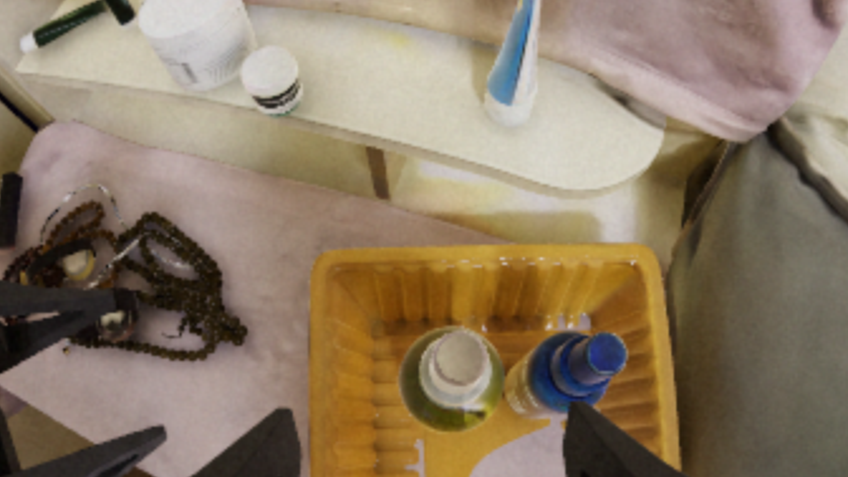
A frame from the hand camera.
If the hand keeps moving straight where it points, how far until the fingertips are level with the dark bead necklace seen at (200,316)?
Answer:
21.4 cm.
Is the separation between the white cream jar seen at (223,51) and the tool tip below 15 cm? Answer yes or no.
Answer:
No.
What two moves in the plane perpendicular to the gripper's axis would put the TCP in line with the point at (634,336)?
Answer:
12.8 cm to the right; 9.7 cm down.
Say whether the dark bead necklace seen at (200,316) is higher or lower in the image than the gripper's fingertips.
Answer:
Higher.
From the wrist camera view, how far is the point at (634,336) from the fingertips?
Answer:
23.7 cm.
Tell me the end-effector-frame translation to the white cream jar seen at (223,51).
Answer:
12.1 cm to the left; 6.6 cm up; 22.9 cm forward.
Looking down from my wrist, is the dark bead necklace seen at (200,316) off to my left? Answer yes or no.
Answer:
Yes.
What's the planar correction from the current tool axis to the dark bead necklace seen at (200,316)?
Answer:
15.8 cm to the left; 10.9 cm down.
